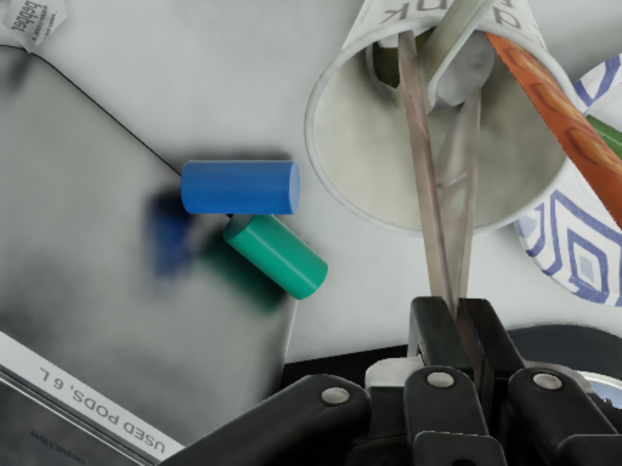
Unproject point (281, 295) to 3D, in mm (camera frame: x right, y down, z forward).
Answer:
(-18, 38, 440)

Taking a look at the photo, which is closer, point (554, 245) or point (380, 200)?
point (380, 200)

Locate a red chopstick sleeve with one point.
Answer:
(608, 182)

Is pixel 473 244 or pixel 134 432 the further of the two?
pixel 473 244

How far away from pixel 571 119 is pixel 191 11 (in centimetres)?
23.1

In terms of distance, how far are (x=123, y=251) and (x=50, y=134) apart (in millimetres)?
68

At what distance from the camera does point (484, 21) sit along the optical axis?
0.693 feet

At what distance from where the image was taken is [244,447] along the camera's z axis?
0.339 feet

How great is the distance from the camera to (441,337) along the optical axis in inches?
5.66

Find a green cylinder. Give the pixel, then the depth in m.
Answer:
[289, 265], 0.420 m

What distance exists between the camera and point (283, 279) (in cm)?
42.5

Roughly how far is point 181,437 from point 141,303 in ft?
0.22

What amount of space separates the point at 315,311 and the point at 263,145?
0.14 metres

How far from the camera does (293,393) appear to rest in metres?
0.12

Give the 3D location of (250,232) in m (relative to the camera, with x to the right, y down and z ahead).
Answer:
(-0.034, 0.000, 0.407)

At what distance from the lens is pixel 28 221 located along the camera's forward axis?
32.8 centimetres

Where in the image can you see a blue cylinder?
(272, 187)

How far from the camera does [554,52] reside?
337 mm

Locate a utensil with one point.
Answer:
(408,78)

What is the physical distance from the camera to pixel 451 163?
9.66 inches
